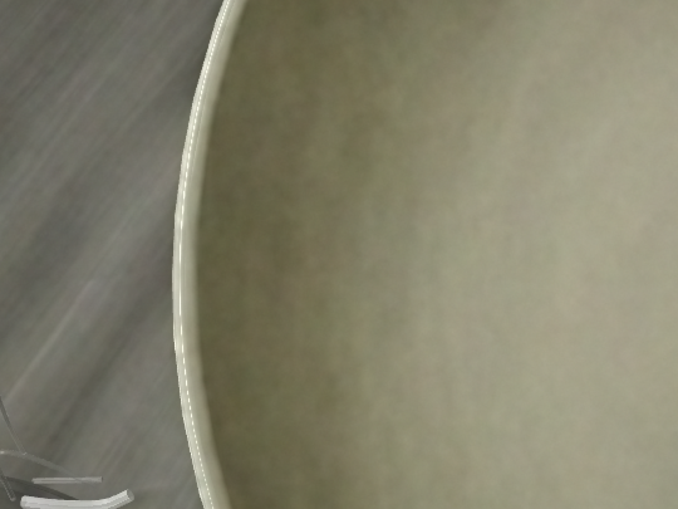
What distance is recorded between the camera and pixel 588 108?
50.2 cm

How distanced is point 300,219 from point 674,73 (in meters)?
0.057

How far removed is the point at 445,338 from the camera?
494mm

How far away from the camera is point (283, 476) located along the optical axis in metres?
0.478

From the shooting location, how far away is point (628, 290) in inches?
19.43

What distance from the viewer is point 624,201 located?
0.497m

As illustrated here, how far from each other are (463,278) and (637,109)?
3.4 centimetres

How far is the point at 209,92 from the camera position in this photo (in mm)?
486

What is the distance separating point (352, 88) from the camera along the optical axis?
498 millimetres

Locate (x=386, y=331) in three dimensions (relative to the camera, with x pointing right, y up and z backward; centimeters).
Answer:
(0.7, -1.1, -49.3)

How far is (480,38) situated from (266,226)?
43mm

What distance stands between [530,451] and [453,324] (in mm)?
21

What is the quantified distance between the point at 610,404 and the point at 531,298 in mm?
19

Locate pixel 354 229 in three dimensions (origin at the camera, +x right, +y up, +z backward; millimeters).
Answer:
(2, 3, -495)

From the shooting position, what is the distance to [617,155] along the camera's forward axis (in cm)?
49.9

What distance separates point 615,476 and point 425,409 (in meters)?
0.028

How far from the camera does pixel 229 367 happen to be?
47.9 centimetres

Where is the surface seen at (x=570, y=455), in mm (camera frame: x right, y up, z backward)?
(32, -28, -489)
